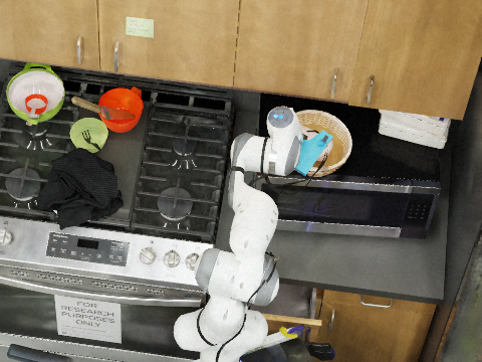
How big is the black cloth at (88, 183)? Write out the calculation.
Physical size ≈ 26.3 cm
Edges: (37, 197), (117, 176)
Size in pixels = √((117 - 37)² + (197 - 176)²) = 83 px
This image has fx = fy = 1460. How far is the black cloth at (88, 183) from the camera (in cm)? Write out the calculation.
Depth = focal length × physical size / size in pixels = 1460 × 26.3 / 83 = 462.6 cm
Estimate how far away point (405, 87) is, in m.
4.11
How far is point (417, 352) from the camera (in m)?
4.80
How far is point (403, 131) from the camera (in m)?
4.34
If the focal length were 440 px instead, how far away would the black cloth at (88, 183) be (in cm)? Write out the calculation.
Depth = focal length × physical size / size in pixels = 440 × 26.3 / 83 = 139.4 cm
